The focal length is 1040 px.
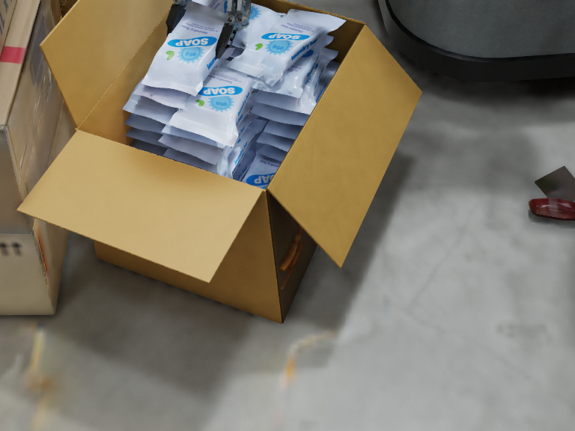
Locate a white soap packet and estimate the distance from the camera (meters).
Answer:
(196,45), 1.351 meters

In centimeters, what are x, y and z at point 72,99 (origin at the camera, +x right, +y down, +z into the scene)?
(-25.8, -13.9, 125.4)

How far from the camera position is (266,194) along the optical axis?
1205 millimetres

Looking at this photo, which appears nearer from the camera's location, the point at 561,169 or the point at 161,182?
the point at 161,182

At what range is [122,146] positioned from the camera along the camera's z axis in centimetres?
124.9

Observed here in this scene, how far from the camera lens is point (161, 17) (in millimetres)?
1406

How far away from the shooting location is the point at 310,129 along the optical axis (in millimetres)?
1275

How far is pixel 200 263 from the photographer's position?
1144mm

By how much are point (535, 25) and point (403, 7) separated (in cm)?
20.4

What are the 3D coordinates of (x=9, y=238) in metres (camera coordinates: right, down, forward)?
(-0.336, 0.028, 1.261)

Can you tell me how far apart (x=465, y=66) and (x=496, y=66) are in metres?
0.047

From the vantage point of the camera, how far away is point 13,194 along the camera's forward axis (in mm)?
1193

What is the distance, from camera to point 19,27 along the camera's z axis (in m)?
1.230

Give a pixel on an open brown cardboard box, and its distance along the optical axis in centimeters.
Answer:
[367,117], 136.1 centimeters

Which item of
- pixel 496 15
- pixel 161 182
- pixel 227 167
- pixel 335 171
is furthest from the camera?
pixel 496 15

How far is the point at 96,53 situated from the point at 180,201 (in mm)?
232

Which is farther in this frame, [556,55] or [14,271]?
[556,55]

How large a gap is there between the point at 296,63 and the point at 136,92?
214 mm

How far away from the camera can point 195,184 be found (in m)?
1.209
